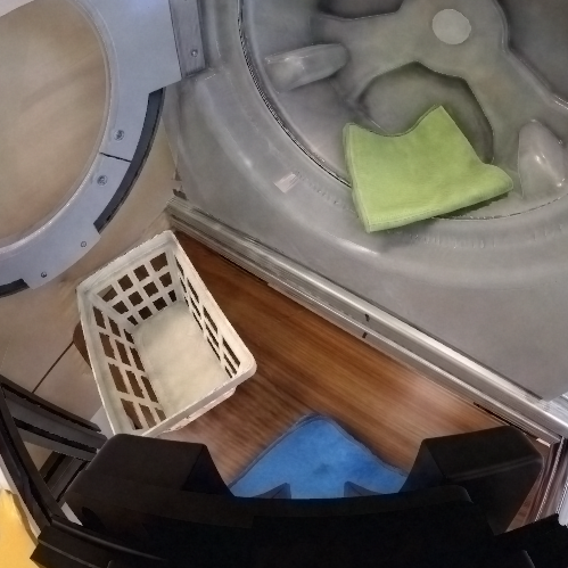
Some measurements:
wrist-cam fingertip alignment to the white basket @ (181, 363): 110 mm left, then 14 mm up
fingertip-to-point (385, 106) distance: 285 mm
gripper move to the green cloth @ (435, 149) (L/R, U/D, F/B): 93 mm right, then 182 mm up, then 122 mm forward
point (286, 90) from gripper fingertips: 254 mm
